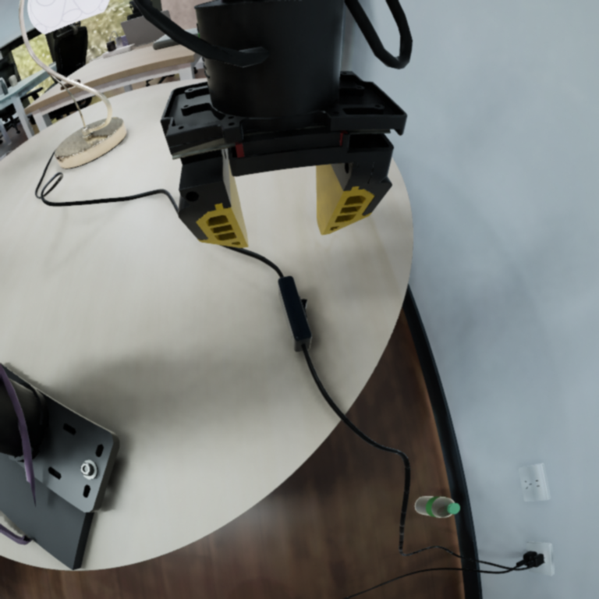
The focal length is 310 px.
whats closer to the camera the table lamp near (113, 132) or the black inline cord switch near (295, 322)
The black inline cord switch is closer to the camera.

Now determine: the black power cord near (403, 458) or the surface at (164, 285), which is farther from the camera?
The surface at (164, 285), by depth.

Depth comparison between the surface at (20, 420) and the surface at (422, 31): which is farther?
The more distant is the surface at (422, 31).

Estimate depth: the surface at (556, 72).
Maybe 29.4cm.

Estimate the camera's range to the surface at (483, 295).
About 66.7cm from the camera.

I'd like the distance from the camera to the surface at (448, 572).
Looks like 62.5cm.

